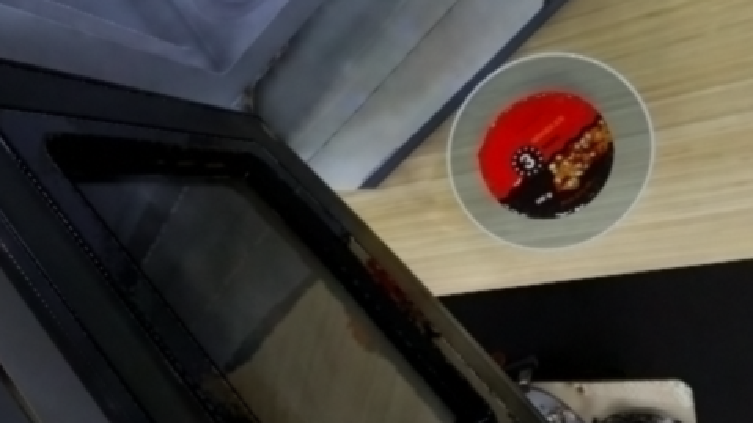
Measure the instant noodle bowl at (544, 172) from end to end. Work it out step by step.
Actual size ≈ 13.9 cm
Edge pixels: (519, 100), (575, 212)
Size in pixels = √((575 - 519)² + (212 - 100)²) = 125 px
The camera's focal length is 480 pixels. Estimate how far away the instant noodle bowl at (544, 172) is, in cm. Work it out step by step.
Depth = focal length · actual size / size in pixels = 480 · 13.9 / 125 = 53.4 cm
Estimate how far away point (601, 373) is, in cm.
124.6
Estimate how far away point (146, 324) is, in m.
0.169
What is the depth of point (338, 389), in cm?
24.1
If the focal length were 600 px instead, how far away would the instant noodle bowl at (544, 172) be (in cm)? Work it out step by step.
Depth = focal length · actual size / size in pixels = 600 · 13.9 / 125 = 66.7 cm
